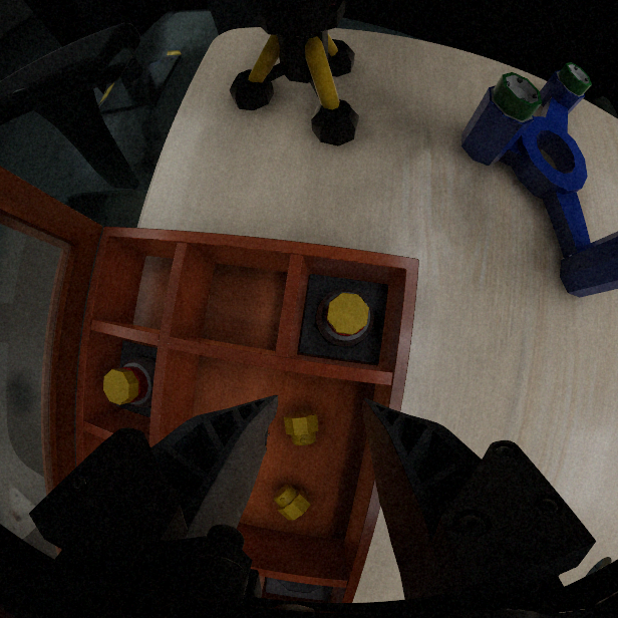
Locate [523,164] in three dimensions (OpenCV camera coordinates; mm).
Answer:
(170, -115, 195)

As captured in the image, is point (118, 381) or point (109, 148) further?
point (109, 148)

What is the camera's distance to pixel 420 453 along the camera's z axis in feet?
0.224

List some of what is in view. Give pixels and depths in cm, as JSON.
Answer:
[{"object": "yellow octagonal block", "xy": [349, 316], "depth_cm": 15.7}, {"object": "stand", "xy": [306, 50], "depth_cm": 16.3}]

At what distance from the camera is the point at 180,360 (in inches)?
7.02

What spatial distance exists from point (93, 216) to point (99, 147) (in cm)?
13.3

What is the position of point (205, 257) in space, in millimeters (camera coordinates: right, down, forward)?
(-67, -33, 195)

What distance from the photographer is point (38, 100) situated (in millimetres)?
191

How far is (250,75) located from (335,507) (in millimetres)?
329

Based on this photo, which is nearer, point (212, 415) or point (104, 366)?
point (212, 415)

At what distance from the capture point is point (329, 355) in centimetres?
19.1

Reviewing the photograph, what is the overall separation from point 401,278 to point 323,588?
22.6cm

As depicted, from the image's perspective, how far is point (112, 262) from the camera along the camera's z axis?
0.180 metres

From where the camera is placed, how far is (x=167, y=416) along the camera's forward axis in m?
0.166

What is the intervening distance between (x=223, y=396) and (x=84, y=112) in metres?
0.320

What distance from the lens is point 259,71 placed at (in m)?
0.195

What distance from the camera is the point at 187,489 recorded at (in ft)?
0.202
